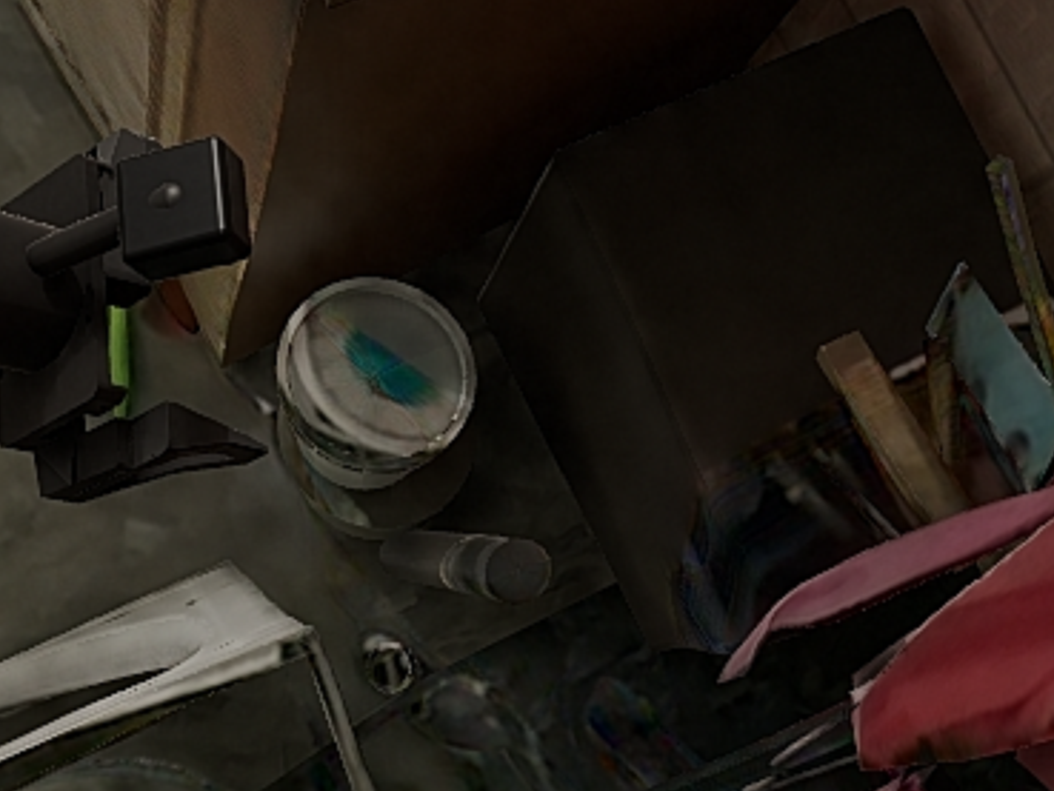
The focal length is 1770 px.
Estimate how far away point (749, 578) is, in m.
1.186
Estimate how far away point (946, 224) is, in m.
1.269
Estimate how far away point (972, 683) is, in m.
0.840
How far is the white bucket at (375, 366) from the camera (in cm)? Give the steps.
Physical size ≈ 14.0 cm
Edge pixels: (329, 285), (419, 466)
Size in the image = √((419 - 329)² + (466 - 285)²) = 202 px
Depth = focal length × physical size / size in the image = 1770 × 14.0 / 202 = 122.7 cm
